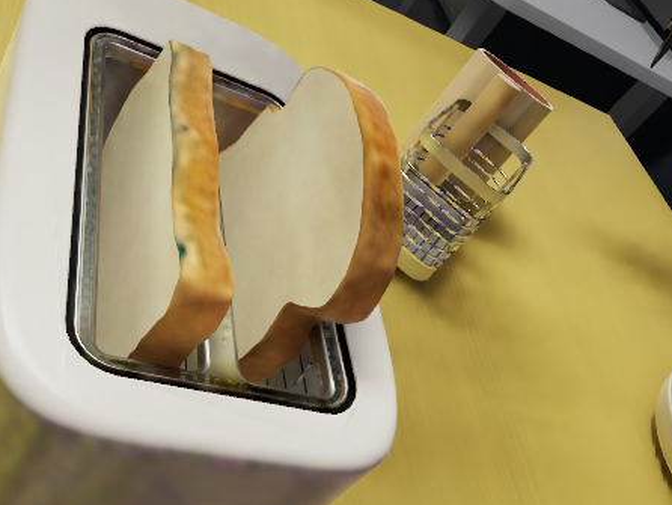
Which is nearer in depth, the surface at 488,38 or the metal wire basket near 428,249?

The metal wire basket near 428,249.

Hey, which is nearer the camera, the surface at 27,159 or the surface at 520,255?

The surface at 27,159.

Along the viewing direction, how far away is the surface at 216,377? Use centimeters. No need to be exact. Don't use digits.

Twenty centimetres.

Using depth, how far is the metal wire basket near 428,249 from the surface at 648,397? Use centimeters. No need to be exact. Don't use digits.

Twenty-four centimetres.

Is the distance from the camera to the surface at 183,445 smaller than the distance from the camera to the surface at 529,109?

Yes.

Estimate how far from the lens the surface at 648,397 is. Use centimeters. No need to be exact. Don't use digits.

Sixty-six centimetres.

How distant is the surface at 520,255 from the surface at 488,38? Use centimeters. No need to be exact. Don't use digits.

One hundred seventy-nine centimetres.

